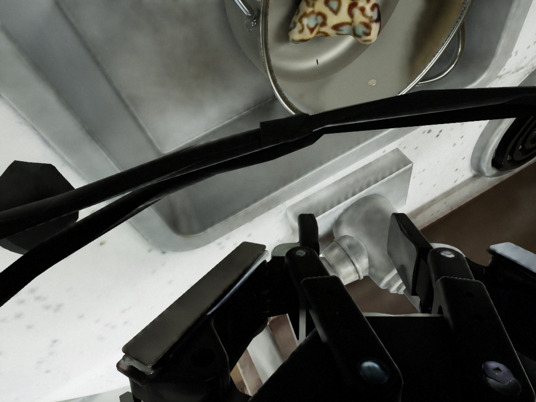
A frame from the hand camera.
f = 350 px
(1) Sideways distance, fingertips to point (410, 70)?
Solution: 4.2 centimetres to the right
(2) Which is closer to your fingertips, point (534, 193) or point (504, 8)?
Solution: point (504, 8)
(3) Determine if the end effector, advanced 18 centimetres along its pointing direction, would still be short of point (410, 70).
Solution: no
